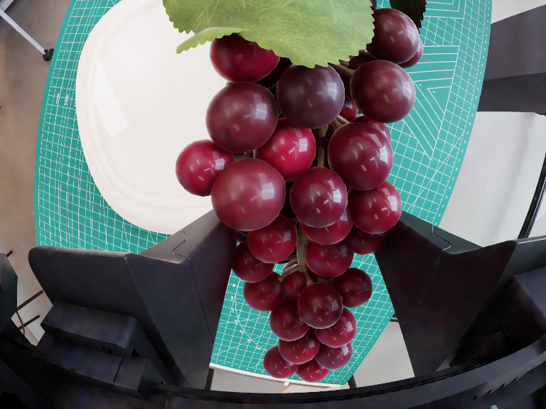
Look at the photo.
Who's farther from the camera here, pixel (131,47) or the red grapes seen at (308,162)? Pixel (131,47)
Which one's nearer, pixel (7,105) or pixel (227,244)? Pixel (227,244)
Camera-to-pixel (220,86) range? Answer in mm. Approx. 153 mm
